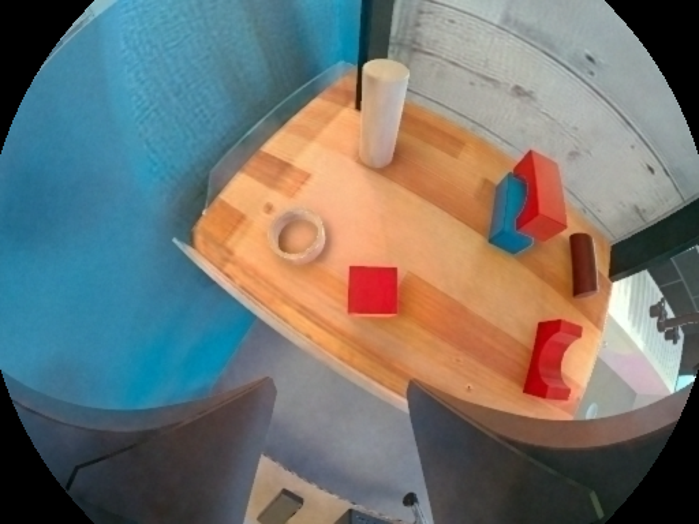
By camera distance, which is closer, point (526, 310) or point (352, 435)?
point (526, 310)

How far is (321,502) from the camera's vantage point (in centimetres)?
40.0

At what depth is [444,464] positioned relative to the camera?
0.169 ft

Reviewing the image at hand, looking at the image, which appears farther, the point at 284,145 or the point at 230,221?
the point at 284,145

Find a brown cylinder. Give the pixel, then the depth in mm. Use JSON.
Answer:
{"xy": [580, 277], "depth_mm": 155}

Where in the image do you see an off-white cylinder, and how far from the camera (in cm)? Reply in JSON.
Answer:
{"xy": [391, 81], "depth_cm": 11.7}

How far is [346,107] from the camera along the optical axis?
226 mm

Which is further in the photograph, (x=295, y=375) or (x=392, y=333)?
(x=295, y=375)

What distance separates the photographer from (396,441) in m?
0.59

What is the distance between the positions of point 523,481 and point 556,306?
21.3 centimetres

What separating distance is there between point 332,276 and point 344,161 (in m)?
0.10

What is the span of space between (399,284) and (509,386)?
0.12 meters

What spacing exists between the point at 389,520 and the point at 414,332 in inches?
24.82

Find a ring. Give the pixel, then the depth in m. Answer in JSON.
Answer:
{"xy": [280, 221], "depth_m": 0.178}

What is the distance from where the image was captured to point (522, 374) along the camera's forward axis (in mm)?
154

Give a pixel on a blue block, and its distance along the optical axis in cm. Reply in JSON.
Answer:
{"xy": [512, 199], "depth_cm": 16.3}

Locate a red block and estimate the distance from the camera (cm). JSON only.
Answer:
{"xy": [538, 216], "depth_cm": 12.9}

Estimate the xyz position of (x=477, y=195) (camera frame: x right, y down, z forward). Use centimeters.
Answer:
(11.2, -5.8, 19.6)

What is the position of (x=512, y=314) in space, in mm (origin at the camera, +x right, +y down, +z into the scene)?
(129, 42, 168)

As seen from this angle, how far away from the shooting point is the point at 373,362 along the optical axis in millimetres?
161

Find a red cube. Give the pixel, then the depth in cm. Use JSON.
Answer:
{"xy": [376, 299], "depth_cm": 14.2}

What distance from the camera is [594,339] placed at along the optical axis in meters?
0.16

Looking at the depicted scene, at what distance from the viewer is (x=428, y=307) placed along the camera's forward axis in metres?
0.17
